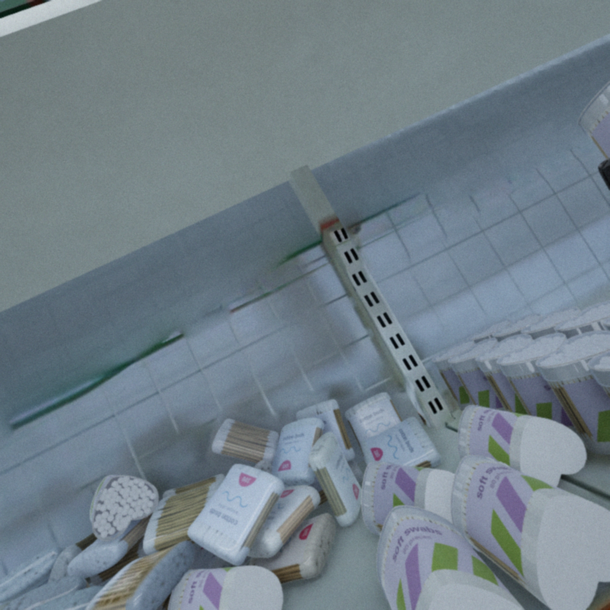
> So how far away from us is the heart swab container at 550,534 in this picture, in mm? Tell me briefly.
Looks like 172 millimetres.
> Measure how far the heart swab container at 550,534 and the swab pack at 338,492 are from each other. Answer in mm. Tell me briefly.
roughly 199 millimetres
> Judging from the image, how far is the spot at pixel 459,552 from the spot at pixel 270,485, in mm? Tell me briefly.
179 millimetres or so.
